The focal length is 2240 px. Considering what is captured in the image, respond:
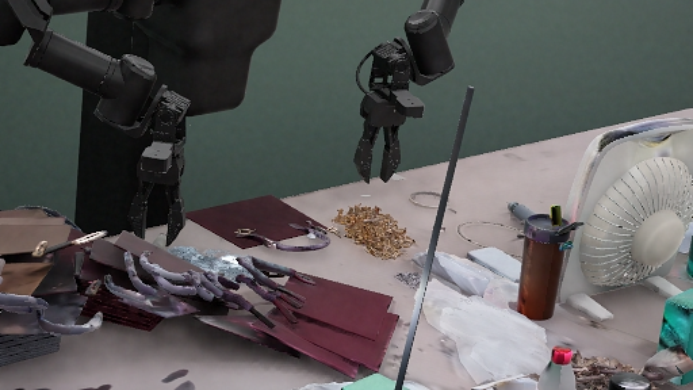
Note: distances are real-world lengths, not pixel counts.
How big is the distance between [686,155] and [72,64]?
116.3 cm

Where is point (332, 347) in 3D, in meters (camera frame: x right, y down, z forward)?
(-0.025, 0.265, 3.891)

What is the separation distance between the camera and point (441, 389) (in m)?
3.848

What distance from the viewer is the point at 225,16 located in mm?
4423

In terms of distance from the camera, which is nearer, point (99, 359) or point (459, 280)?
point (99, 359)

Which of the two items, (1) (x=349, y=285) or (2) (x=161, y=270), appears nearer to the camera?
(2) (x=161, y=270)

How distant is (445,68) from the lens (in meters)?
4.577

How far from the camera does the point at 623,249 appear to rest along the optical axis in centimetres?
417.7

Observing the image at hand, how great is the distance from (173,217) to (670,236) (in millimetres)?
928

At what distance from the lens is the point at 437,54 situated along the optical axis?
4.556 m

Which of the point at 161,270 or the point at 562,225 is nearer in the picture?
the point at 161,270

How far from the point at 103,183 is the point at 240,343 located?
3.047 feet

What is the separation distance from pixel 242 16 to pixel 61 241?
0.792 metres

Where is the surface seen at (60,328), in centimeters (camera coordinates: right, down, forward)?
(-46.4, 21.6, 362.8)

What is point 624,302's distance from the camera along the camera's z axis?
4.275 meters

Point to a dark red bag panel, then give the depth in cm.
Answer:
(286, 220), 447.1 cm

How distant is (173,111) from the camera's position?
4.077 meters

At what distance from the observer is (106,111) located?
4111mm
